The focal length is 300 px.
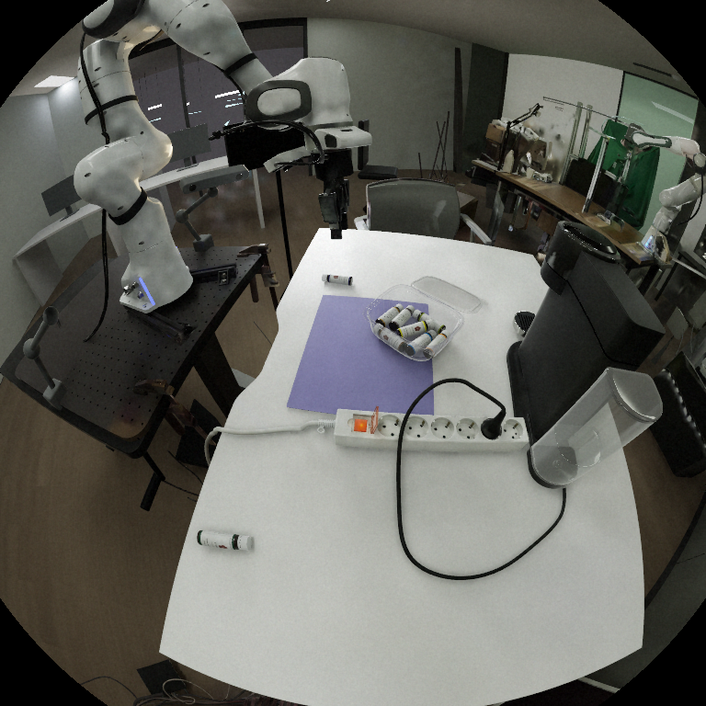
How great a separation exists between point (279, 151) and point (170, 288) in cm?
87.9

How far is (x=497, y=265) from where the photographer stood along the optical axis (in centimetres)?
85.0

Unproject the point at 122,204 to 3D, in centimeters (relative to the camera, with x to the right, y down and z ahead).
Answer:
(-44.1, -28.4, 39.5)

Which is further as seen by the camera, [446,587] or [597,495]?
[597,495]

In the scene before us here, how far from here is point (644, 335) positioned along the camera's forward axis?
0.766ft

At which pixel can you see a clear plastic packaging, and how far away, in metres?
(439, 301), 0.615 metres

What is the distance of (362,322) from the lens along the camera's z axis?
2.144ft

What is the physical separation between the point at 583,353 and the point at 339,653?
0.529 m

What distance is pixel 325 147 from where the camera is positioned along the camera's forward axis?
0.403 m

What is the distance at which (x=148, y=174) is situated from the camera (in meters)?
0.432

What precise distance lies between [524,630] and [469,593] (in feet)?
0.392

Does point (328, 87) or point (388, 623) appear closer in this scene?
point (388, 623)

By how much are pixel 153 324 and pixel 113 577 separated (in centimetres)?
120.3

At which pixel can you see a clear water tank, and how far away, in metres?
(606, 425), 0.258 metres

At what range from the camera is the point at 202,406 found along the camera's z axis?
4.258 ft

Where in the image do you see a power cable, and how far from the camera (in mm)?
[306,425], 468 mm

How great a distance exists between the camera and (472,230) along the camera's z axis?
48.74 inches

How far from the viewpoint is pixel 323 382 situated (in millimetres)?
543

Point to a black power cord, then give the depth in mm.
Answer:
[399,525], 368 mm

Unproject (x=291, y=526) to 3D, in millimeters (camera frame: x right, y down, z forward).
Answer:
(-88, 250, 371)

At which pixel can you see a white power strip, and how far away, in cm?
(430, 435), 42.8 cm

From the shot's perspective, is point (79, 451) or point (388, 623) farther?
point (79, 451)
